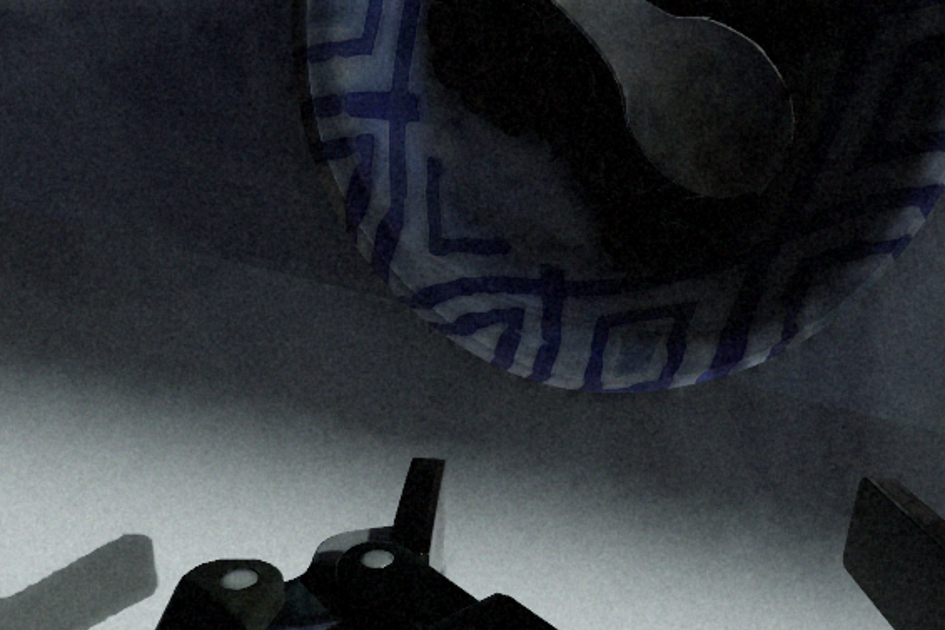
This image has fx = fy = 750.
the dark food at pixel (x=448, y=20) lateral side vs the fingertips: left
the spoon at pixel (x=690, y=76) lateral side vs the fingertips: right
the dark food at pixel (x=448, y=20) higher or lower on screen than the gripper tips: higher
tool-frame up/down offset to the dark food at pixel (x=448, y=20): 10.1 cm up
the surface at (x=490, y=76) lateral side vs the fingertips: left
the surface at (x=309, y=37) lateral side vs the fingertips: left
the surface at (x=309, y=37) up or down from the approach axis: up
